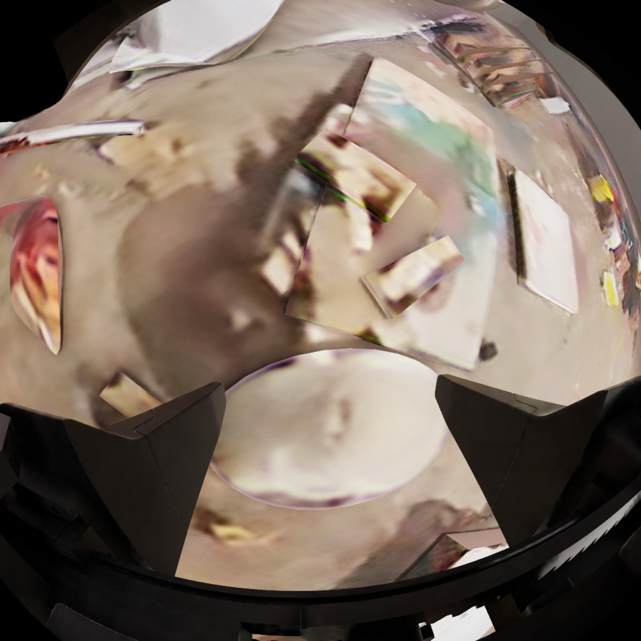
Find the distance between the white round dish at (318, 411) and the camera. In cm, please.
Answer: 24 centimetres.
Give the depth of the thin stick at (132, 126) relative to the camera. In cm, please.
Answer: Approximately 20 centimetres.
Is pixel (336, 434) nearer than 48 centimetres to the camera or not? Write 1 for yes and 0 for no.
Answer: 1
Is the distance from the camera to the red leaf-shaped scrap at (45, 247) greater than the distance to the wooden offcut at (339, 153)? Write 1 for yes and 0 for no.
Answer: 0
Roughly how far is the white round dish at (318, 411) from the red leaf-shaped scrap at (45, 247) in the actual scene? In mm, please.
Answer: Somewhere around 278 millimetres.
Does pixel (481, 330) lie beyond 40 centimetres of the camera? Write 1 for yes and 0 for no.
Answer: 0
